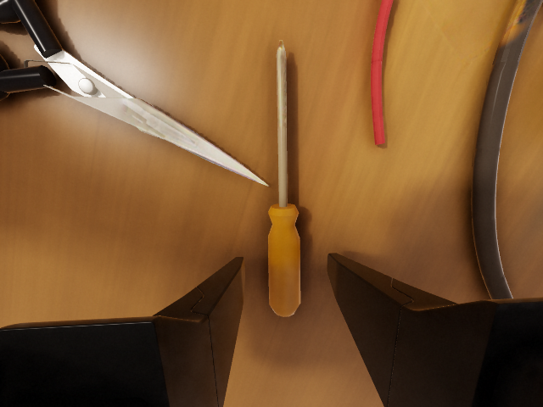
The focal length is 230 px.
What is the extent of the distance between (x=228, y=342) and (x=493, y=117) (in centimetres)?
14.5

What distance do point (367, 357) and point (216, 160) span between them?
9.7 centimetres

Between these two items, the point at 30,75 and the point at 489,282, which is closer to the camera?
the point at 30,75

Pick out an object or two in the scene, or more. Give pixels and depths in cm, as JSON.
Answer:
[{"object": "scissors", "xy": [65, 65], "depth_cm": 9.4}, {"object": "red wire", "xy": [374, 94], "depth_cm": 10.1}, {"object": "screwdriver", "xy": [284, 275], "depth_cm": 10.8}, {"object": "thick black cable", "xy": [493, 277], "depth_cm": 12.2}]

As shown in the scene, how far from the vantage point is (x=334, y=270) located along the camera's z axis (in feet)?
0.325

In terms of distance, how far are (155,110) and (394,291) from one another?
11.3cm

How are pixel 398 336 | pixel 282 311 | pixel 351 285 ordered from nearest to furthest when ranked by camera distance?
1. pixel 398 336
2. pixel 351 285
3. pixel 282 311

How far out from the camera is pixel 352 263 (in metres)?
0.093

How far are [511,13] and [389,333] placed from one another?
0.460 ft

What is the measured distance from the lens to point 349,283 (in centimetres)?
8.6

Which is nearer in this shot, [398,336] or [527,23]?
[398,336]

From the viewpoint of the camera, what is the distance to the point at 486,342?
3.9 centimetres

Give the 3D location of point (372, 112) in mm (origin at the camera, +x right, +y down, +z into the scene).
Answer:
(46, -42, 105)

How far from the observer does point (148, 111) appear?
98mm

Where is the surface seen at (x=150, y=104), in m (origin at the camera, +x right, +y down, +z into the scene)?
(-0.052, -0.043, 0.098)

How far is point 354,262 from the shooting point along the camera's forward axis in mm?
94

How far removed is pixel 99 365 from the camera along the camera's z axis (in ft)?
0.120

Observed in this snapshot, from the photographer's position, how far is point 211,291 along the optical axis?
71mm
